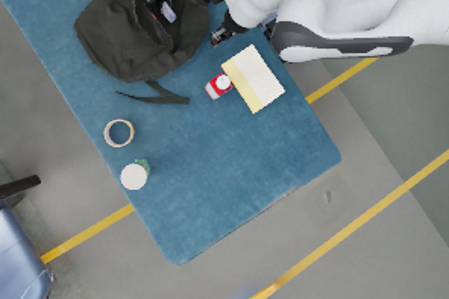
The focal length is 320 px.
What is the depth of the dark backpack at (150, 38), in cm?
104.6
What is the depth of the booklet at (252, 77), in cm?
114.8
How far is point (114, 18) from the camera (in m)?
1.07
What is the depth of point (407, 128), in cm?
208.2
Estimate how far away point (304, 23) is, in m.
0.61
